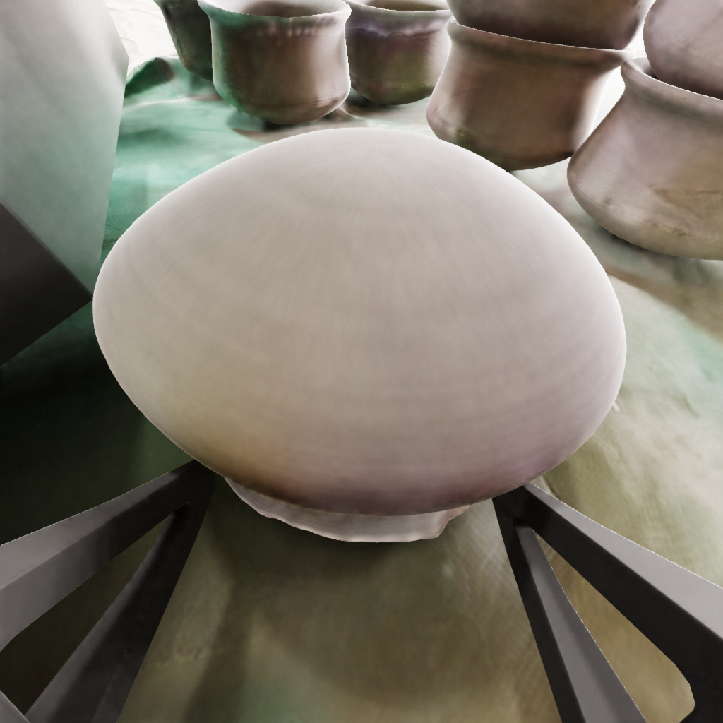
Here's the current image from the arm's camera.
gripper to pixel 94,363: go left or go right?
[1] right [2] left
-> 2
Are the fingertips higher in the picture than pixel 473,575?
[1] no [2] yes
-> 2
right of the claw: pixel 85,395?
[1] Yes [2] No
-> 2
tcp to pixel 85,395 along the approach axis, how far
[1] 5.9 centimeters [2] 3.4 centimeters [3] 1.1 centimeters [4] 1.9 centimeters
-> 1
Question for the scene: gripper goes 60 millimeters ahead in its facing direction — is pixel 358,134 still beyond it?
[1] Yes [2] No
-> 2
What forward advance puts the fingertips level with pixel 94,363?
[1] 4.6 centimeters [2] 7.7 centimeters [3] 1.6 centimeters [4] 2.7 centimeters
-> 2
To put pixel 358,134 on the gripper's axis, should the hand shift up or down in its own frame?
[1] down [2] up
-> 2
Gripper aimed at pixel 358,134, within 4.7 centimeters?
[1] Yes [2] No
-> 2
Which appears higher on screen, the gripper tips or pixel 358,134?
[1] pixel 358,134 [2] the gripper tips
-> 1
